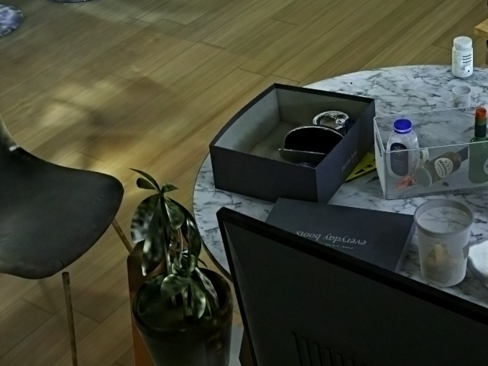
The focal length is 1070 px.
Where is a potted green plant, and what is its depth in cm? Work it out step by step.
Pixel: (192, 322)
Endpoints: (133, 297), (232, 295)
Size in pixels = √((232 - 133)² + (297 - 295)²) = 99 px
Actual size ≈ 18.2 cm
Depth = focal length · actual size / size in pixels = 1070 · 18.2 / 99 = 196.7 cm
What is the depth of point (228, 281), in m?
3.295
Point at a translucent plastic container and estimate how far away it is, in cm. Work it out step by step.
Pixel: (448, 239)
Endpoints: (443, 198), (443, 286)
Size in pixels = 286 - 198 = 88 px
Actual size ≈ 17.3 cm
Depth = focal length · actual size / size in pixels = 1070 · 17.3 / 88 = 210.4 cm
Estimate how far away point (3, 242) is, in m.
2.784
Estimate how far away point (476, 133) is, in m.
2.303
